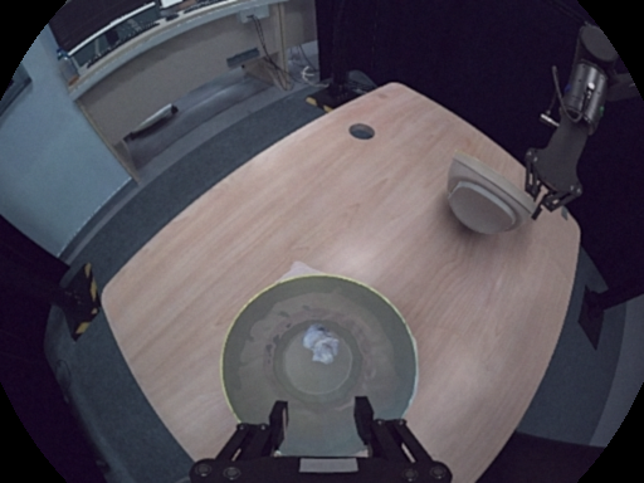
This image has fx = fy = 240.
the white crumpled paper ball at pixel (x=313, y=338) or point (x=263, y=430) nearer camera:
point (x=263, y=430)
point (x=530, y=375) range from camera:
0.225 meters
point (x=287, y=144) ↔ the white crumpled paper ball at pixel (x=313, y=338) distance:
0.321 meters
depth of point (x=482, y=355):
0.248 meters
